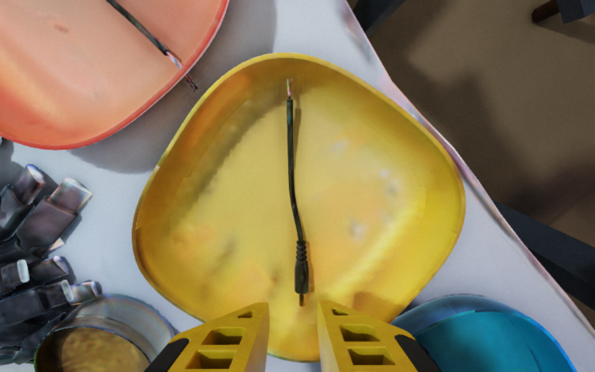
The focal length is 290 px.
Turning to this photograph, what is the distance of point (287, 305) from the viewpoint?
181mm

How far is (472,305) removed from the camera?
0.155 metres

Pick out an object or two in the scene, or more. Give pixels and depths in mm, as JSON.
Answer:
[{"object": "barrel plug cable", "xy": [300, 267], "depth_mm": 167}]

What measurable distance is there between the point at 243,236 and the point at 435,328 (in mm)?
137

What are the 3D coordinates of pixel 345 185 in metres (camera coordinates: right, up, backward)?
(0.027, 0.000, -0.163)

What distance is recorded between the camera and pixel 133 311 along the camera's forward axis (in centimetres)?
17.5

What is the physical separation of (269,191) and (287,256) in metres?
0.042

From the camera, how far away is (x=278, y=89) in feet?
0.472

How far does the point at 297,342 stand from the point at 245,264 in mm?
54

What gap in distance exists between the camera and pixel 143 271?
14.4 centimetres

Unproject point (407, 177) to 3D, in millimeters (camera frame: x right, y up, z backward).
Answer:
(60, 5, -159)

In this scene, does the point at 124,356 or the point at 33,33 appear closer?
the point at 33,33

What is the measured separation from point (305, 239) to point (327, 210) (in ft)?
0.072

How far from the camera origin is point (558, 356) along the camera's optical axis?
164 millimetres

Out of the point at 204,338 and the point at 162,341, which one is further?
the point at 162,341

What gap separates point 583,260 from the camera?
12.24 inches

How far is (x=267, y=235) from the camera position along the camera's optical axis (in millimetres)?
171
